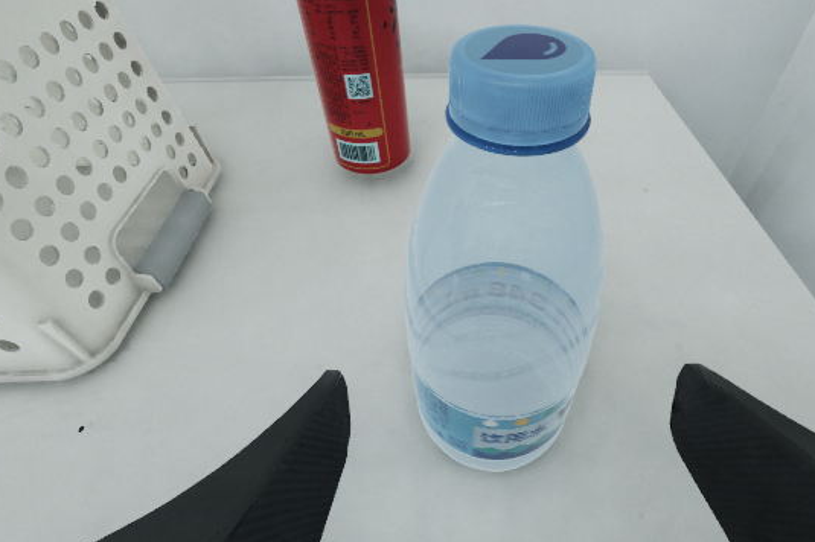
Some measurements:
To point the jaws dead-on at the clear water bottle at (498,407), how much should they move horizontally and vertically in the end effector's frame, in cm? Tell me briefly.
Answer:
Slide 0.2 cm to the left and 1.1 cm down.
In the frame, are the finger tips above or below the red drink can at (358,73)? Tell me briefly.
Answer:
In the frame, the finger tips are below the red drink can at (358,73).
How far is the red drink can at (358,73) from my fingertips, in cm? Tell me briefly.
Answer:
About 21.7 cm.
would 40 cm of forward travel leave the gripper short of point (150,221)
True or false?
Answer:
false
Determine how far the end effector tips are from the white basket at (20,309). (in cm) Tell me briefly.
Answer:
21.1 cm, roughly.
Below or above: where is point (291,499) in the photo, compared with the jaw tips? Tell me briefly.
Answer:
Point (291,499) appears below the jaw tips in the photo.
